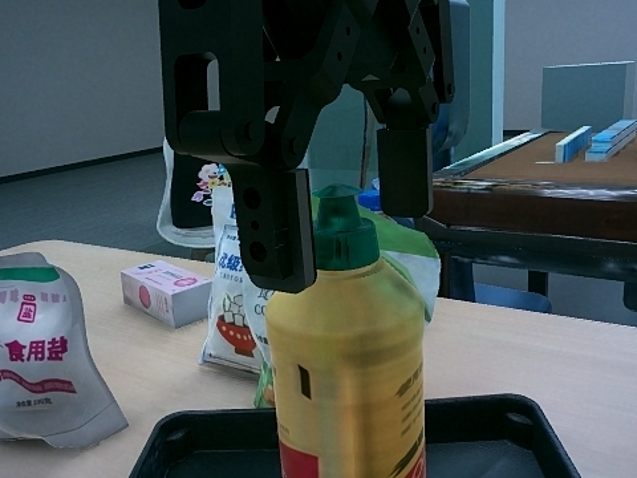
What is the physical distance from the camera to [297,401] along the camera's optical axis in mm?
216

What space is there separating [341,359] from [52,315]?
1.089 feet

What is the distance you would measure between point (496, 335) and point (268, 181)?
0.516m

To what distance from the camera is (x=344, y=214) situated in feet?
0.700

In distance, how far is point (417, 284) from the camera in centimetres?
45.4

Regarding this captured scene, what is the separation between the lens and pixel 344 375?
20.5cm

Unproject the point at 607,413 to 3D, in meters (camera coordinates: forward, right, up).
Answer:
(0.480, 0.230, -0.139)

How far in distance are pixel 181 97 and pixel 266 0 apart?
0.044m

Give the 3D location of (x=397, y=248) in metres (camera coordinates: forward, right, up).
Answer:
(0.452, 0.059, -0.008)

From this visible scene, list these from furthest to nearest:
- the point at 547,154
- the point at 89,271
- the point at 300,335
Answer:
the point at 547,154, the point at 89,271, the point at 300,335

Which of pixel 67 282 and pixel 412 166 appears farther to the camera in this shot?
pixel 67 282

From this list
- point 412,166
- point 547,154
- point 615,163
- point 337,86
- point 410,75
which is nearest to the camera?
point 337,86

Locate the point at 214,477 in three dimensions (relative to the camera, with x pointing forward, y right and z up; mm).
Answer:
(428, -74, -170)

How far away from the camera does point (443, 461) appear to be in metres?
0.428

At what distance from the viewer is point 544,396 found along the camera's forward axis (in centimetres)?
51.0

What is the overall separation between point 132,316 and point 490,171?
906 mm

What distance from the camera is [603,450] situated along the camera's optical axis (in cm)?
43.6

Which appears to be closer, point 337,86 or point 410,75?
point 337,86

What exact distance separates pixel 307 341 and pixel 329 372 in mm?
13

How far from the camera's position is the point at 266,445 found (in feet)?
1.487

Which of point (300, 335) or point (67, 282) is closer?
point (300, 335)

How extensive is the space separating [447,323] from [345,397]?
477mm

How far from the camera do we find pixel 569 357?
57.1 cm
